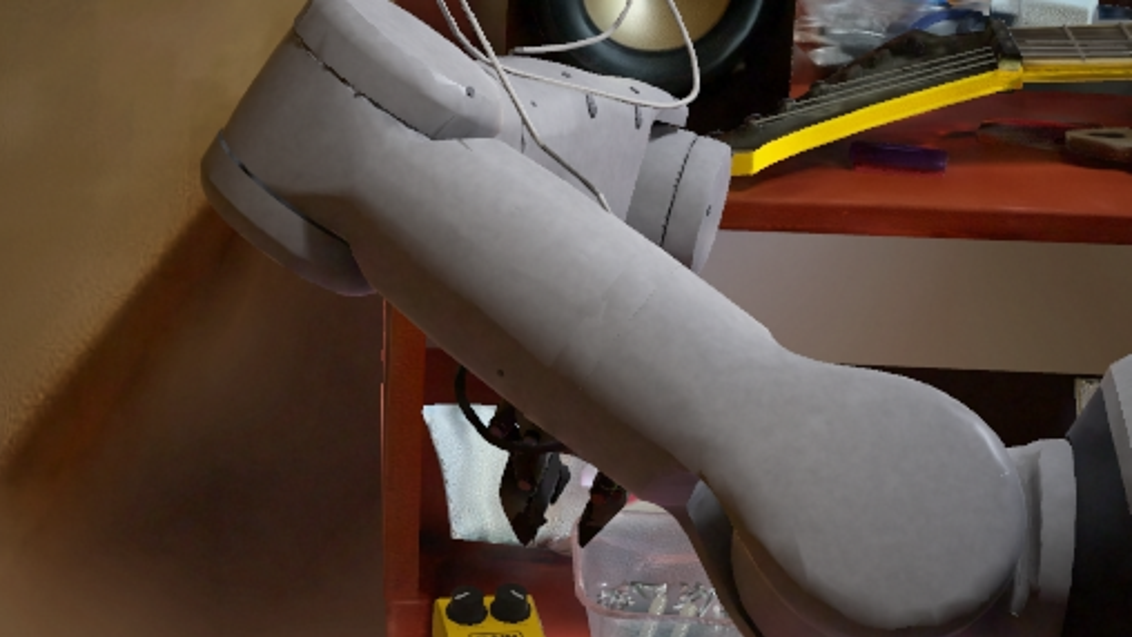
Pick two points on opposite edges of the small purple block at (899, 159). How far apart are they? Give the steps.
Actual size ≈ 5.7 cm
Endpoints: (849, 155), (946, 164)
Apparent size = √((946 - 849)² + (164 - 155)²) = 97 px
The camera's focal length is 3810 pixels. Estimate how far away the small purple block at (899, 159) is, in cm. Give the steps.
Distance = focal length × actual size / apparent size = 3810 × 5.7 / 97 = 223.9 cm
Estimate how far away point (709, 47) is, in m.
2.18
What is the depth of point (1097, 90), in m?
2.29
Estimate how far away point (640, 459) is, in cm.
160.7
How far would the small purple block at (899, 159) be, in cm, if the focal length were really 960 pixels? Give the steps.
Distance = focal length × actual size / apparent size = 960 × 5.7 / 97 = 56.4 cm
